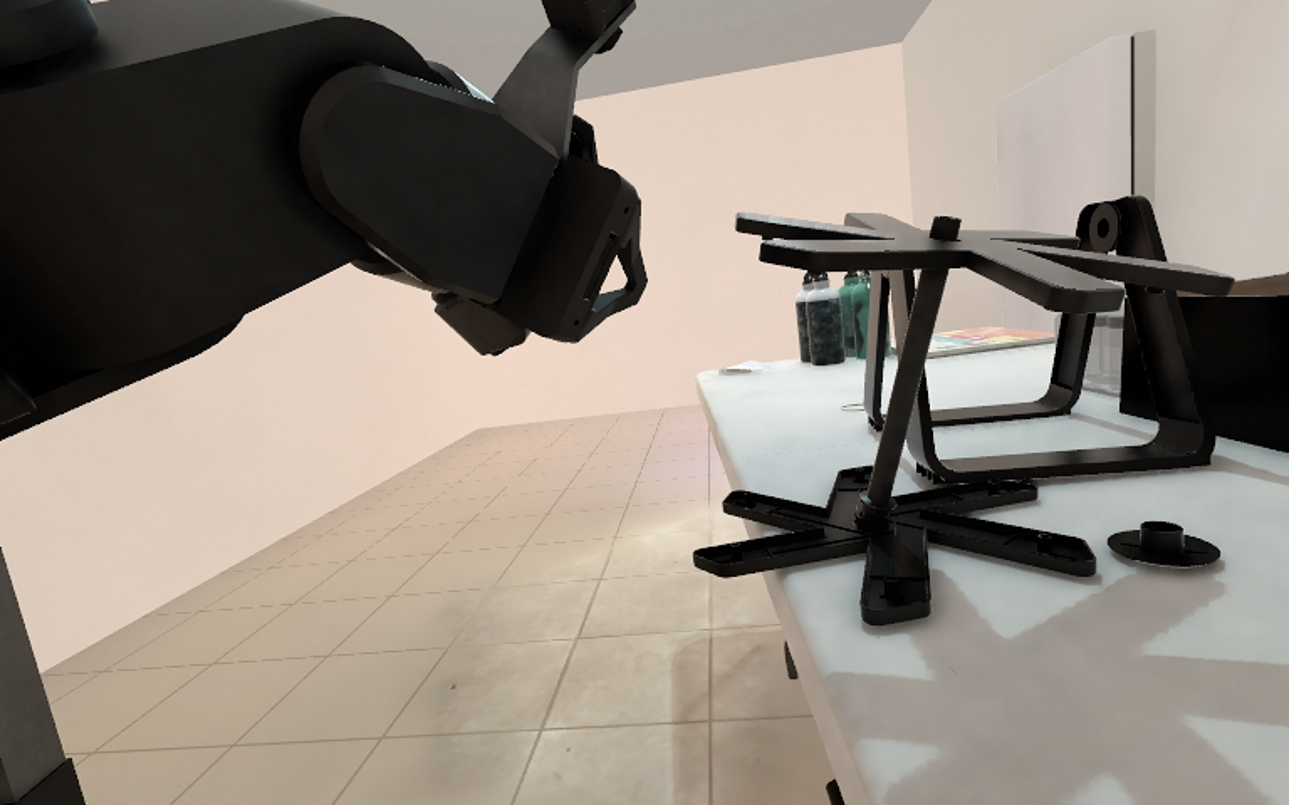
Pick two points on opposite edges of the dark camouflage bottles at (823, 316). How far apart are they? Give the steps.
True size ≈ 18.1 cm
Endpoints: (821, 282), (828, 365)
Apparent size = √((828 - 821)² + (365 - 282)²) = 83 px
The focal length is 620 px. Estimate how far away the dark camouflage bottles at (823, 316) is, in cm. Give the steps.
Depth = focal length · true size / apparent size = 620 · 18.1 / 83 = 135.2 cm
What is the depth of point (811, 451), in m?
0.68
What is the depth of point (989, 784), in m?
0.22
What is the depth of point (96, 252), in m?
0.13
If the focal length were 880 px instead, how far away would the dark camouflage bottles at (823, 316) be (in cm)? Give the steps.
Depth = focal length · true size / apparent size = 880 · 18.1 / 83 = 191.9 cm
